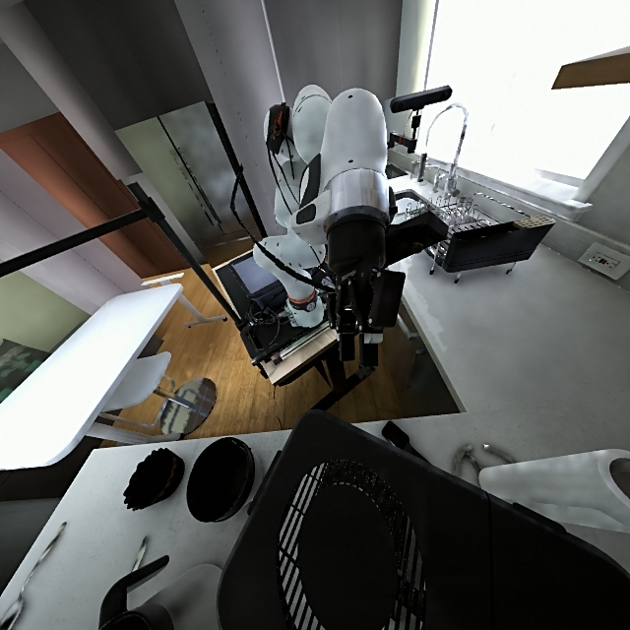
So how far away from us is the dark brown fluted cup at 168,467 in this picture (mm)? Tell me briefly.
Maybe 527 mm.
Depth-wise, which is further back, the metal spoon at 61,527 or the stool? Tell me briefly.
That would be the stool.
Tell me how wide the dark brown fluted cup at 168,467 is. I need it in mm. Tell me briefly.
I'd estimate 116 mm.
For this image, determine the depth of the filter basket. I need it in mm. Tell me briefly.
455 mm from the camera.
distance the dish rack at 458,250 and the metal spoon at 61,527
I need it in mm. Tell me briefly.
approx 1388 mm
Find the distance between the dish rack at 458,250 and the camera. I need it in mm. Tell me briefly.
Looks like 652 mm.
